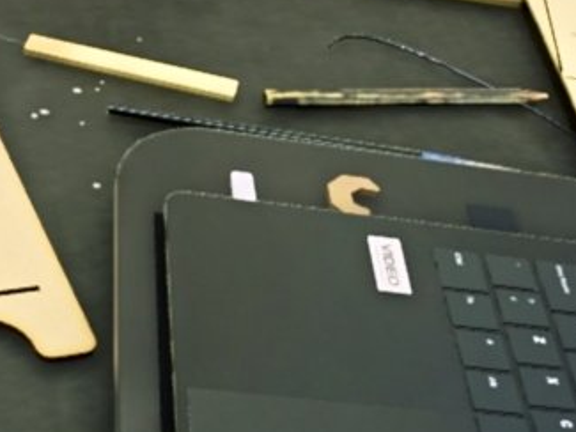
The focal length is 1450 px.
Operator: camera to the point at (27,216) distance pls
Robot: Maybe 50.3 cm.
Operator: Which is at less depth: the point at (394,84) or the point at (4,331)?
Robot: Should be the point at (4,331).
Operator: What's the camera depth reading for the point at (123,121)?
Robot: Estimated at 56.6 cm.
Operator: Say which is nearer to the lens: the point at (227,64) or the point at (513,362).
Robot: It's the point at (513,362).
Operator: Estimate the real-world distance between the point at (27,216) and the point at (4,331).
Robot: Looks like 5.4 cm.
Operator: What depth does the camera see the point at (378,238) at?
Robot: Roughly 50.1 cm from the viewpoint.
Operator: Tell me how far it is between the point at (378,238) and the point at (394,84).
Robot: I get 14.9 cm.
